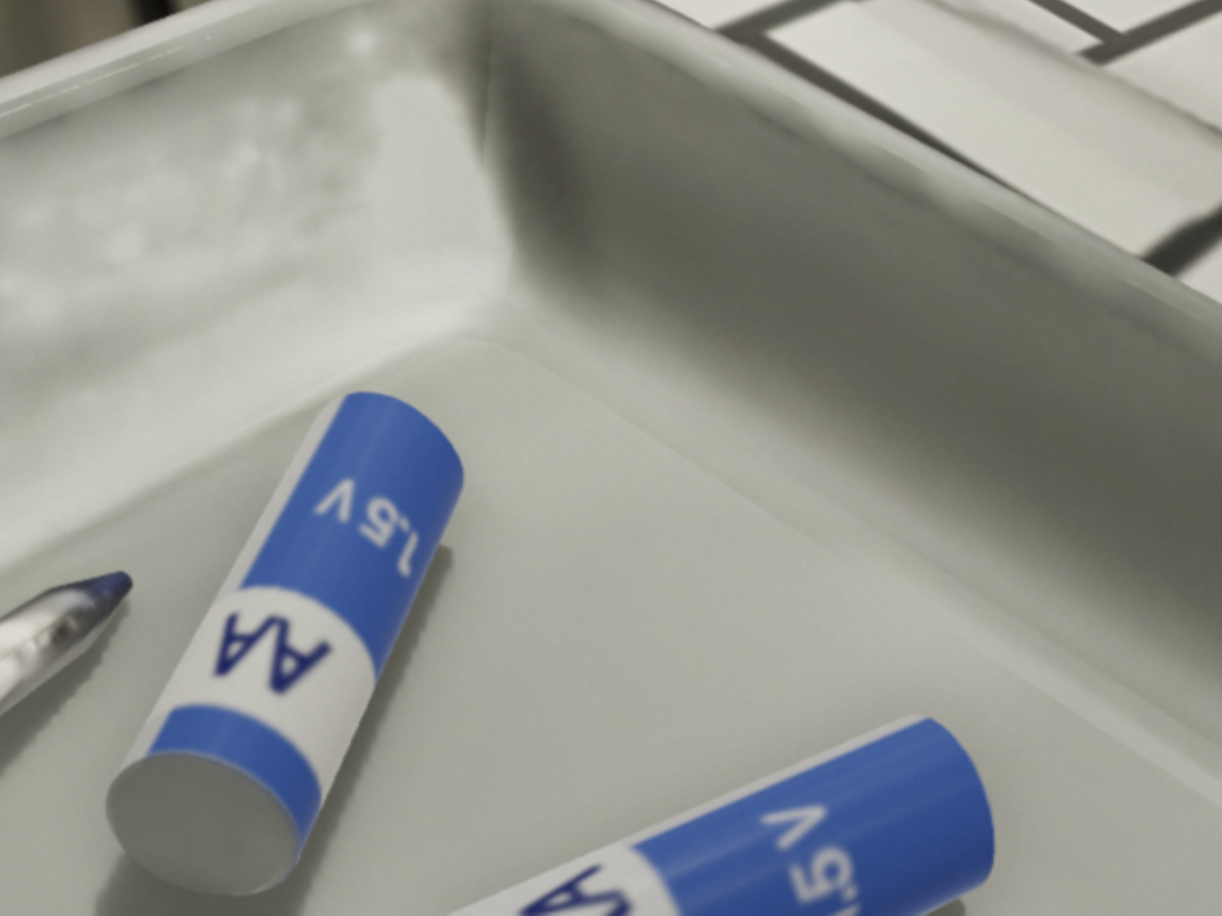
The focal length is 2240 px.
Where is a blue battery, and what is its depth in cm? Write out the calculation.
Position in the image: (300, 686)
Endpoints: (214, 602), (372, 690)
Apparent size = √((372 − 214)² + (690 − 602)²) = 181 px
Physical size ≈ 1.4 cm
Distance = focal length × physical size / apparent size = 2240 × 1.4 / 181 = 17.3 cm
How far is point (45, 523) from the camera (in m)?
0.197
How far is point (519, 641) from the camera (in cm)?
19.5
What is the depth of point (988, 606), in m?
0.207
